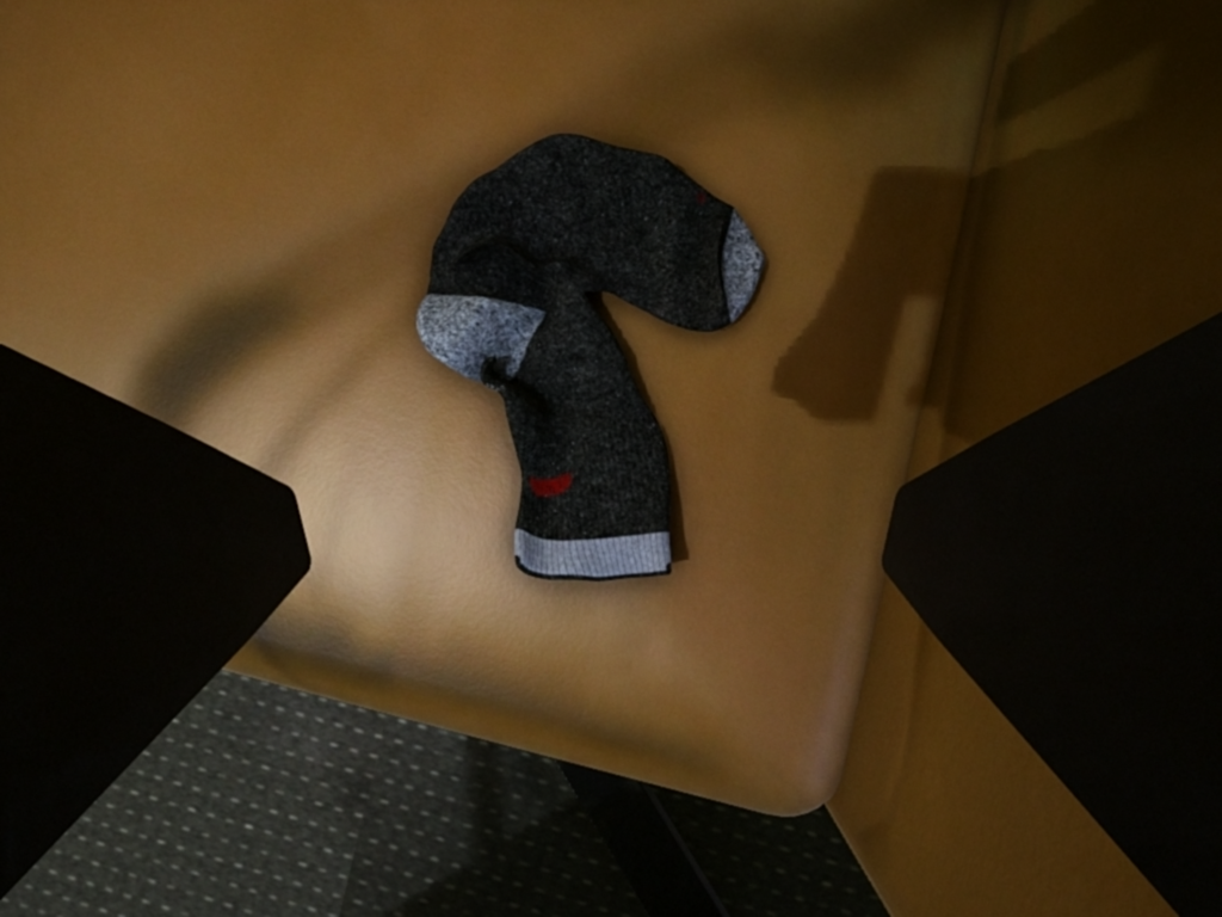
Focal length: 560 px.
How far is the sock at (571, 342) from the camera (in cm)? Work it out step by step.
True size ≈ 18.0 cm
Edges: (514, 534), (630, 149)
Size in the image = sqrt((630 - 514)^2 + (534 - 149)^2) = 402 px
Distance = focal length * true size / size in the image = 560 * 18.0 / 402 = 25.1 cm
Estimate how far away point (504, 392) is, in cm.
23.9
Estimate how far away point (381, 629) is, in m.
0.268
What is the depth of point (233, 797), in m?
0.717
